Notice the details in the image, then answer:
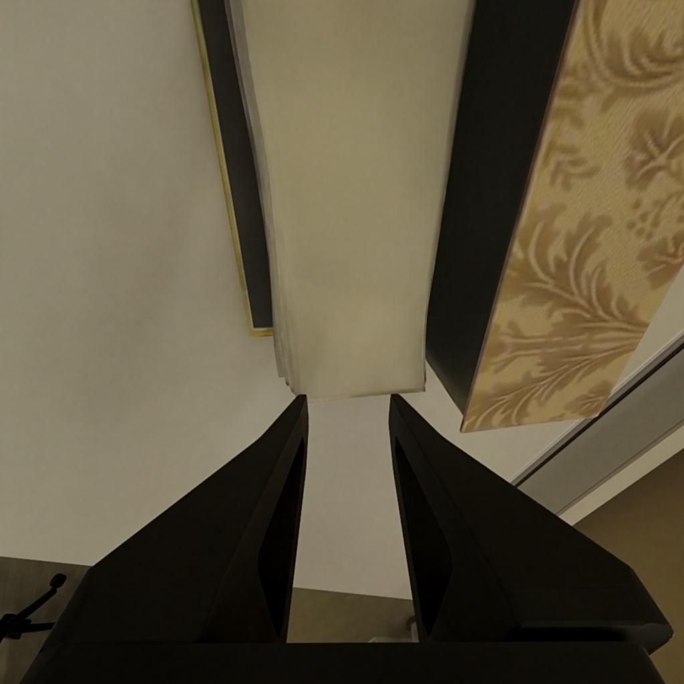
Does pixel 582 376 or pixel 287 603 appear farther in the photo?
pixel 582 376

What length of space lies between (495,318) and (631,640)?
0.112 metres

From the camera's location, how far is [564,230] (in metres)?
0.120

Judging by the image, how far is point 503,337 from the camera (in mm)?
143

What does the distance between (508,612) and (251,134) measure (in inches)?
7.19

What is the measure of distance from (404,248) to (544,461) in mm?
380

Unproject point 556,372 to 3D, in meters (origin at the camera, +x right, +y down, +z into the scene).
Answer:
(0.106, 0.015, 0.159)

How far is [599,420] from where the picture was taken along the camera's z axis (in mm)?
369

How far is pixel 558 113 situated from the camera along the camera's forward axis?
0.327 ft

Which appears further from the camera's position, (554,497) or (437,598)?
(554,497)

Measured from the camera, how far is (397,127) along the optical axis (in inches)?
5.24

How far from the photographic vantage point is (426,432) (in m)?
0.082

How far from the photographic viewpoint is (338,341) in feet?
0.598

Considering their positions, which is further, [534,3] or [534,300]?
[534,3]

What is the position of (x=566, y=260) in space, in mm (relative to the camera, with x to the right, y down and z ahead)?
(88, -32, 127)

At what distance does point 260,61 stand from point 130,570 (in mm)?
151

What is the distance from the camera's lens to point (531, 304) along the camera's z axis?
13.6 cm
